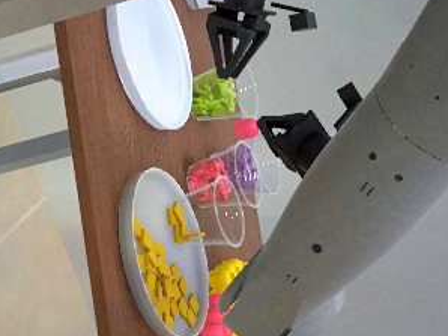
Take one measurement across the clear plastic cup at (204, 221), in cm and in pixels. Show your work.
True span ~ 7.8 cm
Opposite edges: (204, 187), (204, 245)
Span in the image = 245 - 187 = 58 px
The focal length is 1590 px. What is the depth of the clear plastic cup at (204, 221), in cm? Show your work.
Depth = focal length * true span / span in the image = 1590 * 7.8 / 58 = 213.8 cm
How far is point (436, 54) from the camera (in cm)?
138.4
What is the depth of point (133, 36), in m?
2.201
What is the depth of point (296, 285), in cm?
153.9
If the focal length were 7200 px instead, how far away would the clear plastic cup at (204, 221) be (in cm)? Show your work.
Depth = focal length * true span / span in the image = 7200 * 7.8 / 58 = 968.3 cm
